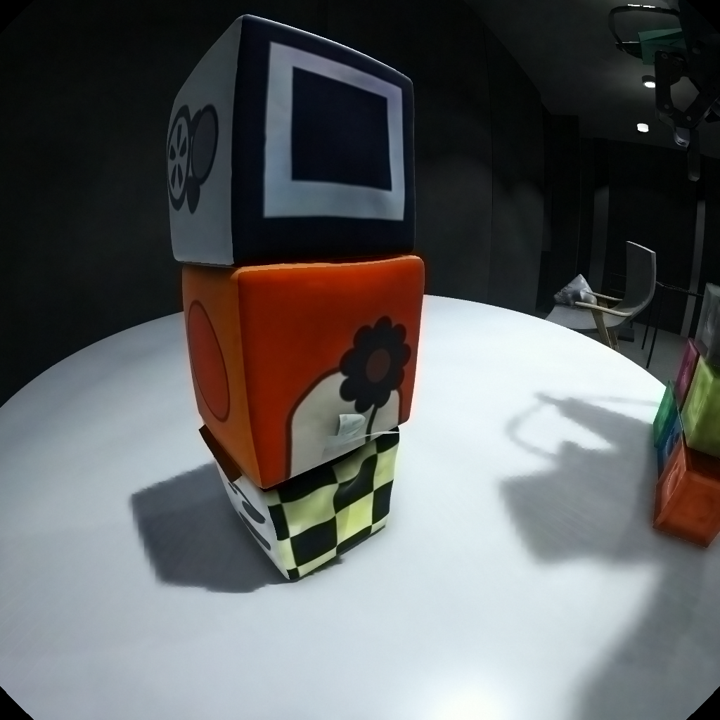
Operator: Find the distance between the spot at x=541, y=332 and the camera.
Robot: 55.3 cm
Operator: Is the spot at x=84, y=475 in front of the blue patterned cube near x=308, y=187, as seen from the camera? Answer yes or no.
Robot: No
Operator: Tell me the distance from the viewpoint to the armchair near x=602, y=325.
Robot: 166.6 cm
Operator: Find which of the spot at x=305, y=643 and the spot at x=110, y=181 lies farther from the camera.
Robot: The spot at x=110, y=181
Operator: Less than 4.9 cm between the lens and the spot at x=300, y=205? Answer yes or no.
Robot: No
Operator: Please estimate how far the blue patterned cube near x=308, y=187 lies from the spot at x=300, y=205.
Robot: 0.6 cm
